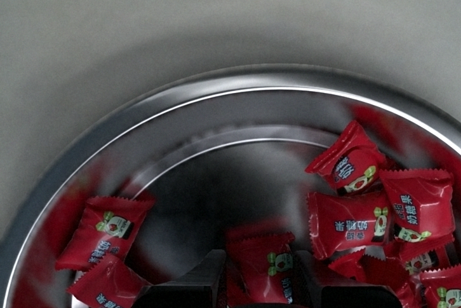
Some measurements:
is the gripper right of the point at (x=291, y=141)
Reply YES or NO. NO
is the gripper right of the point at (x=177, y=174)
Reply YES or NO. YES
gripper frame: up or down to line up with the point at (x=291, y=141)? In the end effector's frame, pointing straight at the point at (x=291, y=141) requires the gripper to move up.
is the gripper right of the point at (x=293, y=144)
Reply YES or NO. NO
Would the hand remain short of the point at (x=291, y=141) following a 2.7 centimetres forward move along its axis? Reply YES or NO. NO
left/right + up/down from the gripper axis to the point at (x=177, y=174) In the end effector's frame, pointing the fingers straight at the point at (x=177, y=174) calls for a shift of 0.036 metres to the left and 0.043 metres up.
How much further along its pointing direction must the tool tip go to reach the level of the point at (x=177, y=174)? Ignoring sideways offset, the point at (x=177, y=174) is ahead of the fingertips along the tool axis by 0.011 metres.
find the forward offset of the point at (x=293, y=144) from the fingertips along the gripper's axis The approach-axis offset between the TCP and the point at (x=293, y=144) is 0.012 metres.
